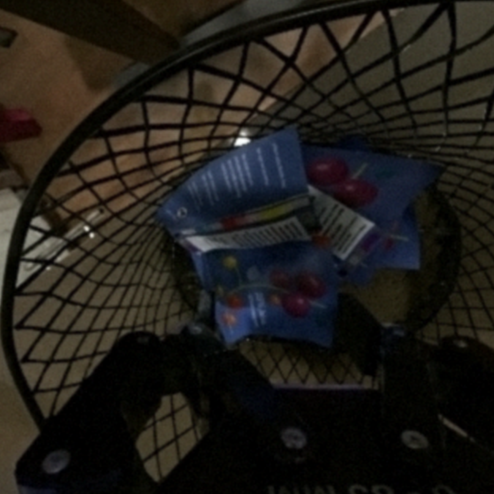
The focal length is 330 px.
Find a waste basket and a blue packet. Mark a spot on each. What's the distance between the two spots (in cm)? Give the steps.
Waste basket: at (360, 2), depth ≈ 5.8 cm
Blue packet: at (200, 217), depth ≈ 14.4 cm
Difference across the image ≈ 4.2 cm
Depth difference = 14.4 - 5.8 = 8.6 cm
Straight-line distance = sqrt(difference across the image^2 + depth difference^2) = sqrt(4.2^2 + 8.6^2) = 9.6 cm
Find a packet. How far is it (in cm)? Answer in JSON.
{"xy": [360, 235], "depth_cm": 14.2}
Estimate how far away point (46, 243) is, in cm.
110.7
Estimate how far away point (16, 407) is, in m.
0.29
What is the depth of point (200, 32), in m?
0.87
